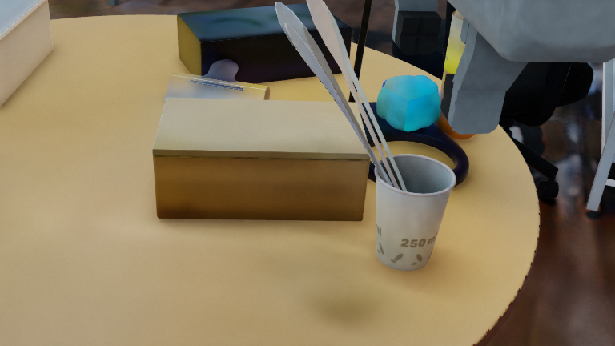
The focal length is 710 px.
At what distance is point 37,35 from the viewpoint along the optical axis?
1095 mm

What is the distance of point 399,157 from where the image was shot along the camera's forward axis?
715 mm

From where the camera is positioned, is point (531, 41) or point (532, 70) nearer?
point (531, 41)

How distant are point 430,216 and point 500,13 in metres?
0.496

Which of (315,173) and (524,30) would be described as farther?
(315,173)

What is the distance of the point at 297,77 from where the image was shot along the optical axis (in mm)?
1115

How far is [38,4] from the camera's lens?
3.543ft

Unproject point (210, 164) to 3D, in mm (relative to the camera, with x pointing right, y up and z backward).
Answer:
(-101, 9, -733)

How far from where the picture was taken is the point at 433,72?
6.669 ft

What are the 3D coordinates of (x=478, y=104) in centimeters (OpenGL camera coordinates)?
(6.1, 2.4, -25.0)

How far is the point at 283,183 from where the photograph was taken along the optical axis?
75.0 centimetres

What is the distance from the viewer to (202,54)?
103.1 centimetres

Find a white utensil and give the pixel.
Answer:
(315,6)

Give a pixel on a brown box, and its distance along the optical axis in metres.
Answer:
[225, 192], 0.752 metres

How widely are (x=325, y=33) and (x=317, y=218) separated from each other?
0.208 meters

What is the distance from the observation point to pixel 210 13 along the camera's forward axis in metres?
1.135

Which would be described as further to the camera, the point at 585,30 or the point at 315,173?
the point at 315,173

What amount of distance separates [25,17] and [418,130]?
1.950 ft

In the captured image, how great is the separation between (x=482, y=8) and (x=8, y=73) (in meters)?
0.931
